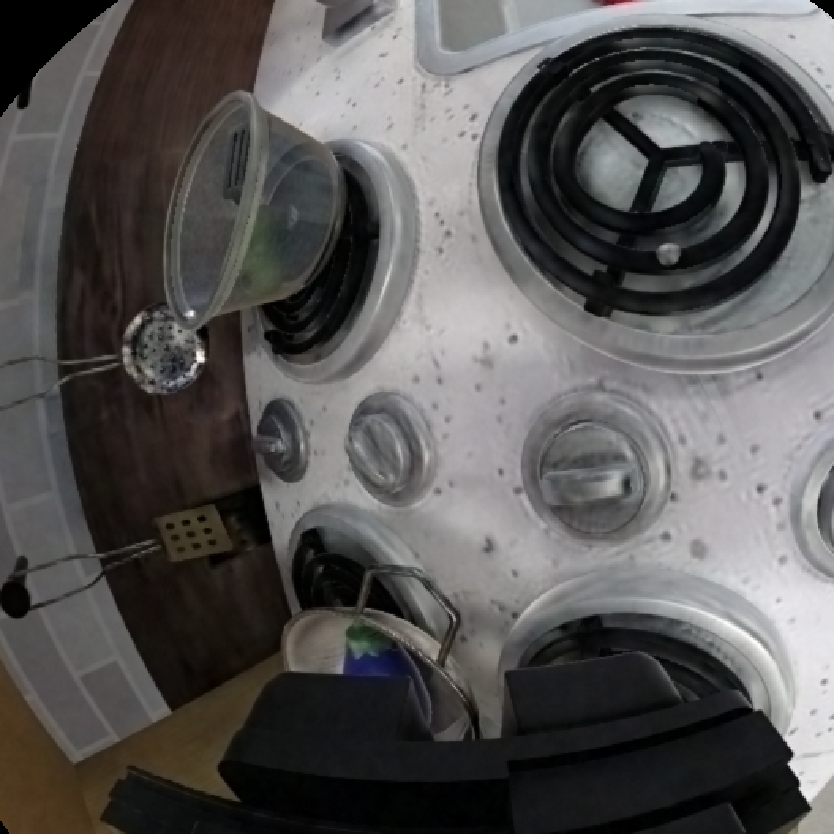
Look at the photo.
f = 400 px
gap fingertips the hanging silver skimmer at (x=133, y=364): 22.5cm.
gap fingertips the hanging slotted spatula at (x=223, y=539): 16.0cm.
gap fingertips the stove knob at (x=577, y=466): 10.4cm.
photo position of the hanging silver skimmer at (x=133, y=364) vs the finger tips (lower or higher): Higher.
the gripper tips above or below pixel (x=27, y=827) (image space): Above.
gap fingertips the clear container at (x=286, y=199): 20.6cm.
